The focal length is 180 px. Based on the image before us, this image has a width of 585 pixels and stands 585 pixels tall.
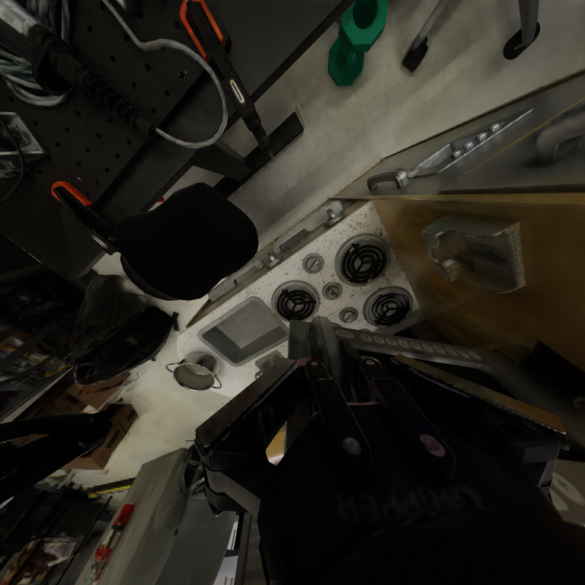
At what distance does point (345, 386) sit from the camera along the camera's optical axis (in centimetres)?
12.3

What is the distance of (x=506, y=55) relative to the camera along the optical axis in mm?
664

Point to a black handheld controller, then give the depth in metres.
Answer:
(49,53), 0.165 metres

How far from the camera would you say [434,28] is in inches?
25.37

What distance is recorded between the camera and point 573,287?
13.5 centimetres

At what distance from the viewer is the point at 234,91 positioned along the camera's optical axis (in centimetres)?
18.2

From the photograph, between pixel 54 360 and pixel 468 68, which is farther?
pixel 54 360

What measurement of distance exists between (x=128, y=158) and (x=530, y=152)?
0.44 meters

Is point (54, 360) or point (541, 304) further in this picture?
point (54, 360)

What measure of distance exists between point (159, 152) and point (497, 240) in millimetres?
393

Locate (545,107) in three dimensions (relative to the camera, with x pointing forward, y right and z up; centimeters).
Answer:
(23.7, 33.0, 24.1)

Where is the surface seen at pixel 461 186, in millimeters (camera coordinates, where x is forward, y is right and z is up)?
(195, 182, 114)

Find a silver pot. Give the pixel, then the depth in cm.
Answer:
[187,375], 61.4 cm

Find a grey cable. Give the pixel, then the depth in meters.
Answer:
[171,44], 0.163 meters

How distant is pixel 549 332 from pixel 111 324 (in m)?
1.33

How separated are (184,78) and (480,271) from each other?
0.39 meters

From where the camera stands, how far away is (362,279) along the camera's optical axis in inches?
18.26

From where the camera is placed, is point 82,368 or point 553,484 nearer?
point 553,484

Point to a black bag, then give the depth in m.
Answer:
[93, 324], 0.835 m

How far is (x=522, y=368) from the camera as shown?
0.23m

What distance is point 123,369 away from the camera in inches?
39.38
